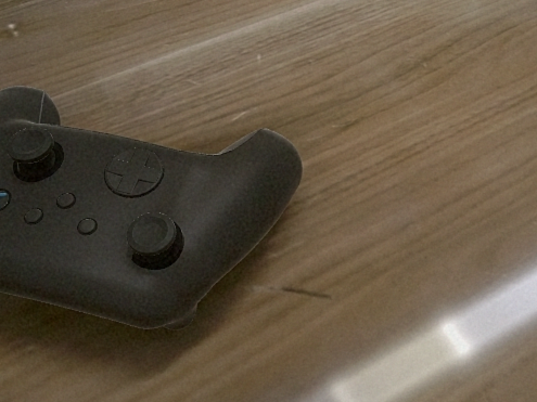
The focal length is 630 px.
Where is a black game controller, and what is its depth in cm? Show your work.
Location: (151, 211)
Opposite edges: (101, 317), (133, 138)
Span in the image = sqrt((133 - 101)**2 + (317 - 138)**2) = 182 px
True span ~ 7.4 cm
Depth = focal length * true span / span in the image = 630 * 7.4 / 182 = 25.6 cm
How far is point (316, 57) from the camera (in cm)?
35.5
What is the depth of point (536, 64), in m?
0.350
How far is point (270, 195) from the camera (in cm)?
25.9
